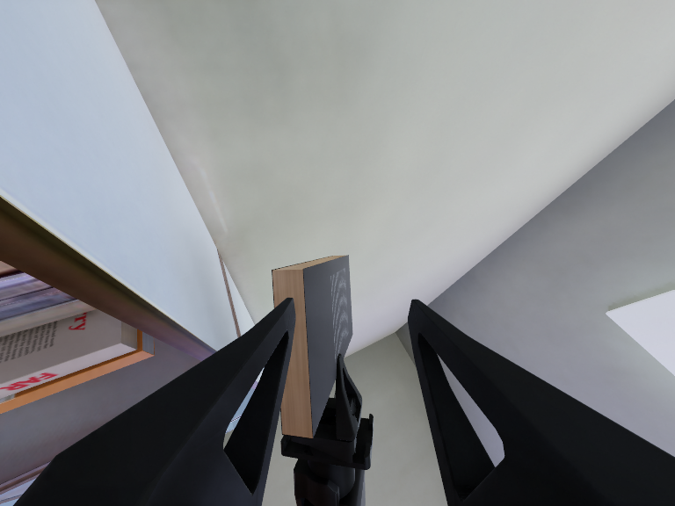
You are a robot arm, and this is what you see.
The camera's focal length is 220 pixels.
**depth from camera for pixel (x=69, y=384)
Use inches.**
Depth: 8.6 in.

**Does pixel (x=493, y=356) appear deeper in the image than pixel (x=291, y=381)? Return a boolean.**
false

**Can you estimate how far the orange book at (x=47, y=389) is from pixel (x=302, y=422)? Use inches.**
That's roughly 9.7 in.

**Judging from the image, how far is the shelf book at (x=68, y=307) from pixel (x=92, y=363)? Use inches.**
2.3 in or so.

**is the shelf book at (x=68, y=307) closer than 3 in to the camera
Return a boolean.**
false

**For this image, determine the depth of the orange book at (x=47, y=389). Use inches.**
Around 8.2 in.

